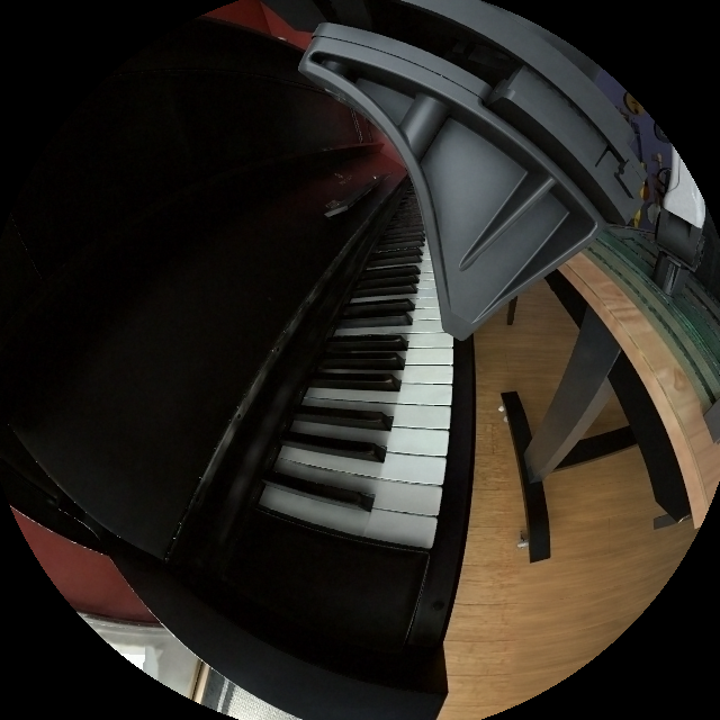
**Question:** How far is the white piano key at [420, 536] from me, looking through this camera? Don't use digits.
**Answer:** Fifteen centimetres.

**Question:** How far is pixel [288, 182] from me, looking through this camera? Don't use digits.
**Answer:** Thirty-eight centimetres.

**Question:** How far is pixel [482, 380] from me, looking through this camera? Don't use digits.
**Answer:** One hundred nine centimetres.

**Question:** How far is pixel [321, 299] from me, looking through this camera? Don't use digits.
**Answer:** Thirty-two centimetres.

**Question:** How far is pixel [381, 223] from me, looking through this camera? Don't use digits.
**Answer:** Fifty-four centimetres.

